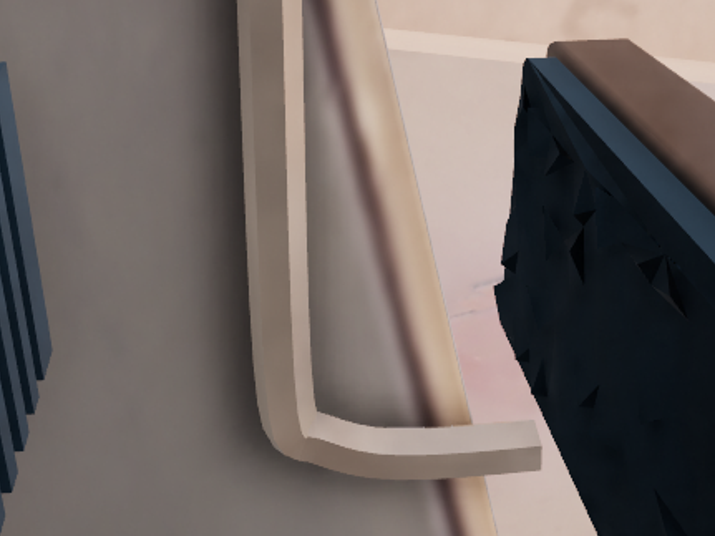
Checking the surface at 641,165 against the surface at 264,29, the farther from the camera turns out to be the surface at 264,29.
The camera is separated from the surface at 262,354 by 11 cm.
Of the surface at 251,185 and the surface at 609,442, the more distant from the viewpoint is the surface at 251,185.
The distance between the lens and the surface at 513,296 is 7 cm.
